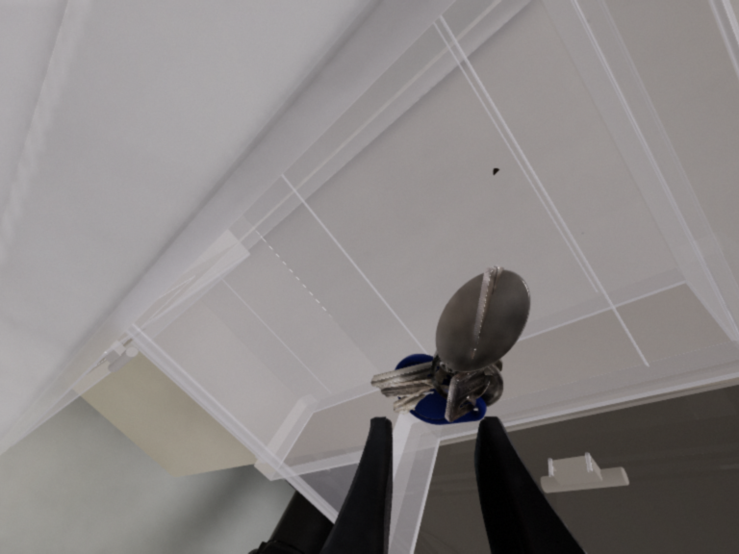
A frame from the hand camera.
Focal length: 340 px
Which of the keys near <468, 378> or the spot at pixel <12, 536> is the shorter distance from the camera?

the keys near <468, 378>

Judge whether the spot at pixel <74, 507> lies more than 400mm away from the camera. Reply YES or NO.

YES

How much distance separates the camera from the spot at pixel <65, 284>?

60mm

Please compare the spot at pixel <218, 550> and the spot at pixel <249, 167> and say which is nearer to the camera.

the spot at pixel <249, 167>

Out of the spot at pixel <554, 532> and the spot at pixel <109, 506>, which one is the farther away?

the spot at pixel <109, 506>

